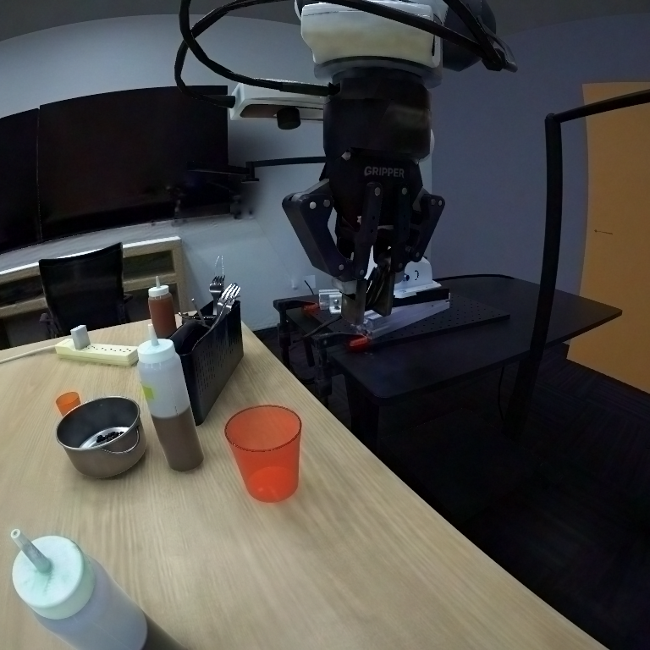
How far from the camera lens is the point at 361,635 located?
0.171 meters

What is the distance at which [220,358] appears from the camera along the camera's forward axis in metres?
0.517

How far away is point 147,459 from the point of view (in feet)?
1.178

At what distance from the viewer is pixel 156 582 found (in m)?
0.203

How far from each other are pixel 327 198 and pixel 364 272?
6.1cm

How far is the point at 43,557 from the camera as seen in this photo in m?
0.079

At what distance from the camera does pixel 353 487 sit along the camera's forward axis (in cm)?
32.8

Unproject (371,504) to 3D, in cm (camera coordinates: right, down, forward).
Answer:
(4.7, 18.1, 30.4)

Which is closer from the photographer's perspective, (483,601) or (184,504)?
(483,601)

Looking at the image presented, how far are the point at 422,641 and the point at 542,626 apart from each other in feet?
0.325

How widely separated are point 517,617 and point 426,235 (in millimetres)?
321

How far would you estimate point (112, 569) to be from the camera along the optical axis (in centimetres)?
20.5

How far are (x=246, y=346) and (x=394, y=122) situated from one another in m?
0.592

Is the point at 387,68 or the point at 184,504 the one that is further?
the point at 184,504

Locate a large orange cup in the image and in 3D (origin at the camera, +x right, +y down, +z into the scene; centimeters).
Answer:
[272,477], at (-4.9, 14.4, 29.1)

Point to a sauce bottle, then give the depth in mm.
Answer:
(168, 427), 319 mm

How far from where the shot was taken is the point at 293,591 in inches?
8.33

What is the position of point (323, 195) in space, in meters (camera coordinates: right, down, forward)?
(-0.001, -0.078, 0.191)

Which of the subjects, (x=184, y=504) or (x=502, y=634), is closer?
(x=502, y=634)

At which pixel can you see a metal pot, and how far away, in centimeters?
[126, 412], 40.1 centimeters
